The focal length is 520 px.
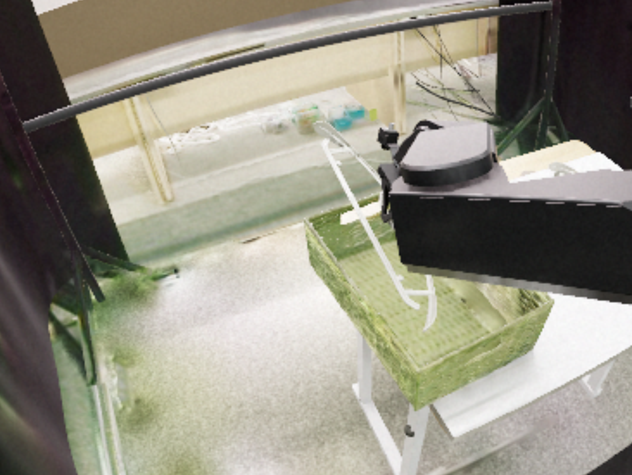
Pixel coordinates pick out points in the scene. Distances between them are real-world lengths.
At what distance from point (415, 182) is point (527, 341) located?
0.502m

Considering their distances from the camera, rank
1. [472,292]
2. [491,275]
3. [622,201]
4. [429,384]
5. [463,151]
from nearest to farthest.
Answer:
1. [622,201]
2. [491,275]
3. [463,151]
4. [429,384]
5. [472,292]

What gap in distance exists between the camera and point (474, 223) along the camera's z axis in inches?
14.98

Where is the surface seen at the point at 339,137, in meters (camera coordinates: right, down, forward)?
(0.044, -0.180, 0.919)

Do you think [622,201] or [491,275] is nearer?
[622,201]

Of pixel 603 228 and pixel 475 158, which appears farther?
pixel 475 158

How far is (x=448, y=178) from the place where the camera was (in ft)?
1.300

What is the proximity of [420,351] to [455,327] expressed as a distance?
3.20 inches

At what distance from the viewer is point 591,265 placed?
1.056 ft

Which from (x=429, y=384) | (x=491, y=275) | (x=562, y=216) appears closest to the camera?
(x=562, y=216)

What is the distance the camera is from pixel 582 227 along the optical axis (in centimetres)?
31.7

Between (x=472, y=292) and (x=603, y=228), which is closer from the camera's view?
(x=603, y=228)

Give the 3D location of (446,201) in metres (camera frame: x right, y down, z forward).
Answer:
(0.101, -0.028, 0.391)

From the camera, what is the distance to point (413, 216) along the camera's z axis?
420mm

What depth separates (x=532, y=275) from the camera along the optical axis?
36.0cm

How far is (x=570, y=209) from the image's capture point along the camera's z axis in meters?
0.319

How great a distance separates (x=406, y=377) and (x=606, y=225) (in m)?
0.492

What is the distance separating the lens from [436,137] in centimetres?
50.3

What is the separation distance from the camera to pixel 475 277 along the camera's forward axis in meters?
0.410

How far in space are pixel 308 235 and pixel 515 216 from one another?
0.631 meters

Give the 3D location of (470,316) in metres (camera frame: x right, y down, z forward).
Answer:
(0.278, 0.139, 0.889)

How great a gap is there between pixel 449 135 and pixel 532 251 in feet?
0.596

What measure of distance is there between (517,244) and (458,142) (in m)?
0.134
